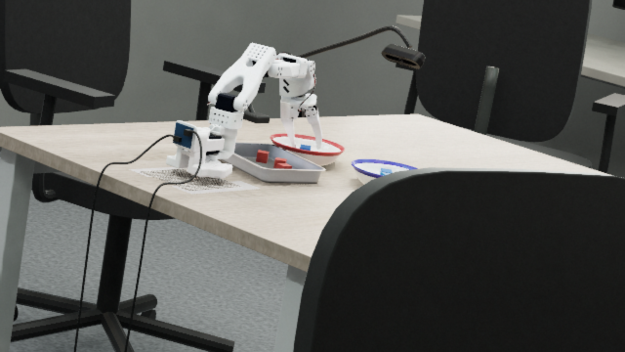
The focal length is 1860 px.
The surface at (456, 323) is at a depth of 1.67 m.
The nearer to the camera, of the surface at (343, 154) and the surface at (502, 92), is the surface at (343, 154).
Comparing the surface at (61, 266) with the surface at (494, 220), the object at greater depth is the surface at (61, 266).
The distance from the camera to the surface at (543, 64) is 5.01 m.
